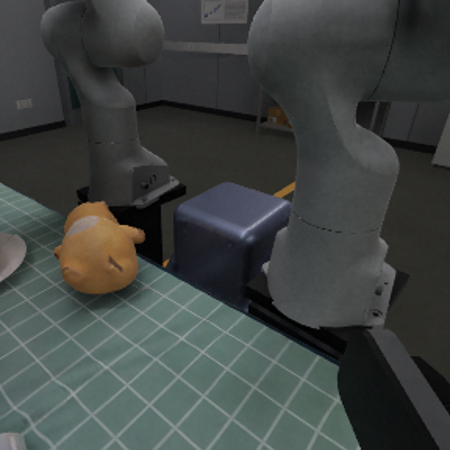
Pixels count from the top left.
1. What's the approach-axis offset to the spot at (107, 403) from the fingertips?
17.7 centimetres
2. Sideways, where's the spot at (58, 333) compared to the fingertips?
Left: 16.8 centimetres
3. Hey, is the spot at (0, 421) within 84 centimetres of your fingertips right now? (yes/no)
Yes
4. By how much, and which way, is the spot at (107, 403) off to the side of the gripper?
Left: 8.2 centimetres
